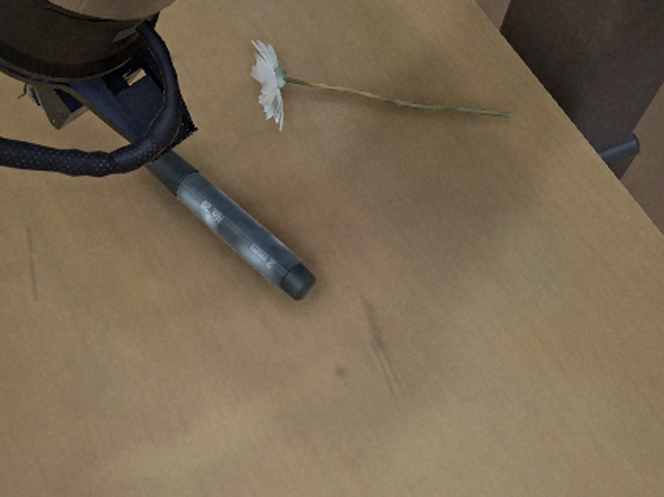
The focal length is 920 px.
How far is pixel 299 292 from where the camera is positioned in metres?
0.509

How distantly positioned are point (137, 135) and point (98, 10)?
0.243 ft

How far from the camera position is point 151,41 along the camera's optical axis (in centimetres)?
30.9

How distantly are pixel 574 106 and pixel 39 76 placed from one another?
447mm

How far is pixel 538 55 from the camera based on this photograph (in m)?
0.680

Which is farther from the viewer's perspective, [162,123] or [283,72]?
[283,72]

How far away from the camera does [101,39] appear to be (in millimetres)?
303

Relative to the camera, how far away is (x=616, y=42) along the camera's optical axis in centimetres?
61.7

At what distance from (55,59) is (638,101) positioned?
0.517 meters

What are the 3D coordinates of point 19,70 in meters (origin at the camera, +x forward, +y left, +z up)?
(0.323, 0.110, 0.063)

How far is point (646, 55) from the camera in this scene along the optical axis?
2.139 ft

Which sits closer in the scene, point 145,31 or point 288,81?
point 145,31

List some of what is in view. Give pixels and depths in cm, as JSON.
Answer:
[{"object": "white daisy flower", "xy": [272, 76], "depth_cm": 57.5}, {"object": "dark marker", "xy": [201, 194], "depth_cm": 52.9}]

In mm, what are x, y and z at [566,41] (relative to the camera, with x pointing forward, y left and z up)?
(644, -163, 144)

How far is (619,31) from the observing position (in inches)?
23.93

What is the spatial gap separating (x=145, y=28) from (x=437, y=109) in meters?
0.322

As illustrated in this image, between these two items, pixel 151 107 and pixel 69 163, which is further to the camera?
pixel 151 107

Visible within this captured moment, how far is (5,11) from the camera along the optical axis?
29.3 centimetres
